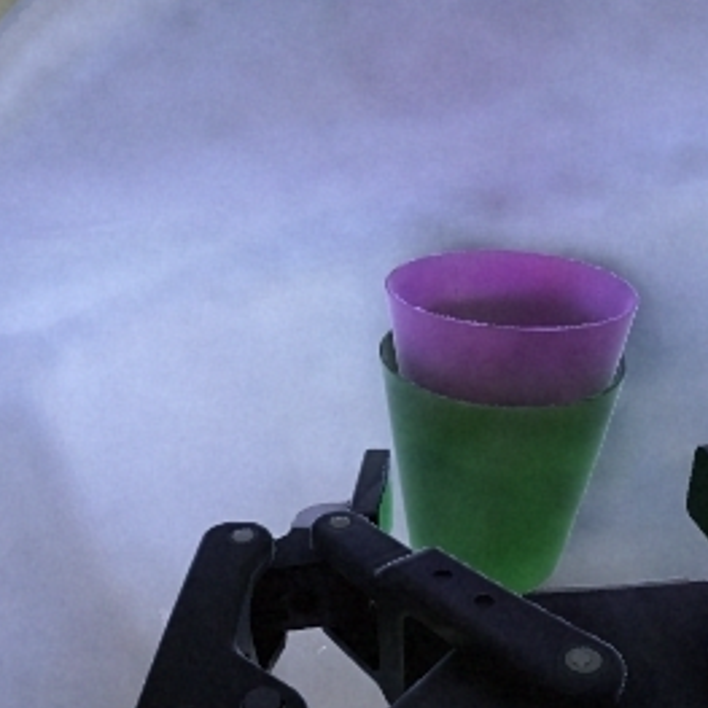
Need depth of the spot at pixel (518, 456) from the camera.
Estimated at 15.0 cm.

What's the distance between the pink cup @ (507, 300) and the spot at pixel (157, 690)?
17.5 cm or so.

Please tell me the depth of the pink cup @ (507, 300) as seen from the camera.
Roughly 20.7 cm from the viewpoint.

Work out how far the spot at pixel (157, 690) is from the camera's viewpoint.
About 6.6 cm.

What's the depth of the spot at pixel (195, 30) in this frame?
7.8 cm from the camera.

